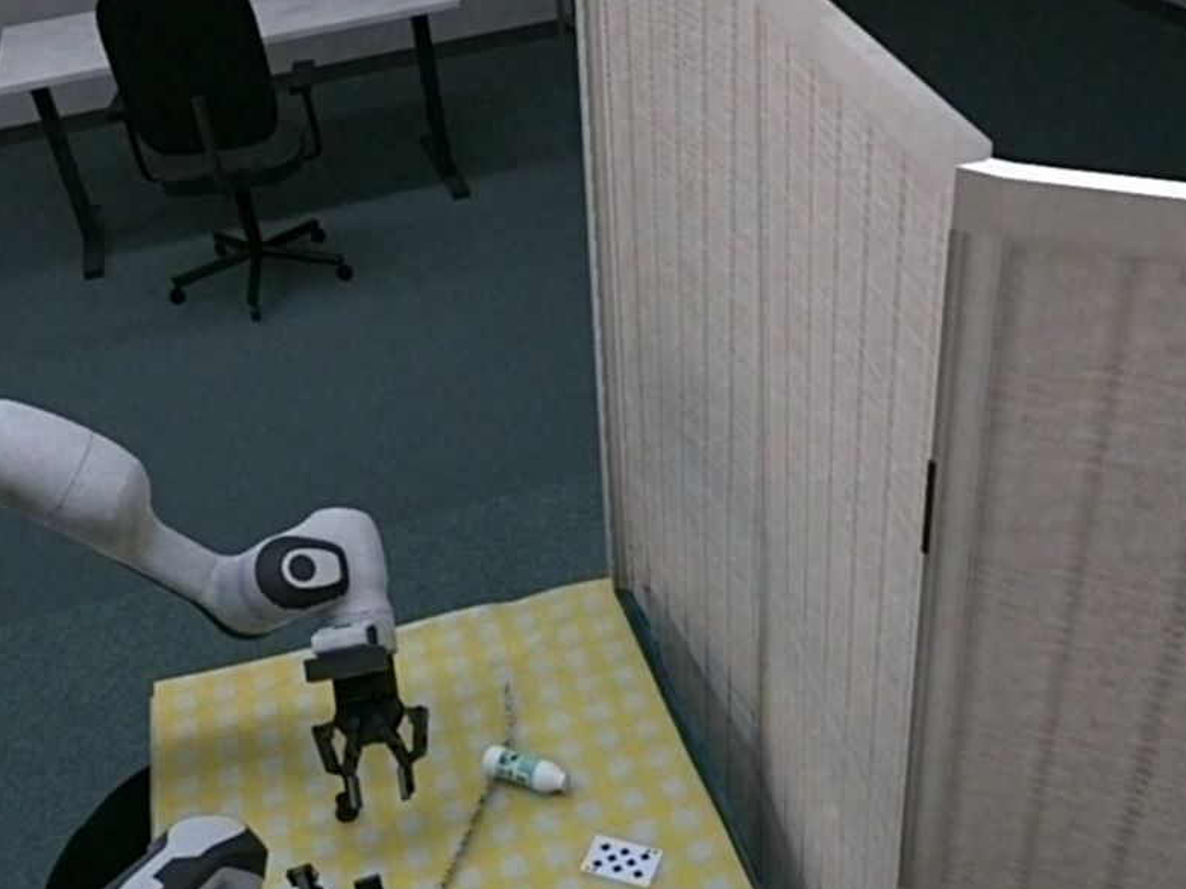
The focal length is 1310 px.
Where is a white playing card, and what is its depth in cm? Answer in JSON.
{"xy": [628, 870], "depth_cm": 157.4}
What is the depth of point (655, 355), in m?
1.743
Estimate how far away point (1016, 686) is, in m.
0.926
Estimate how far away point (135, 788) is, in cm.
249.3
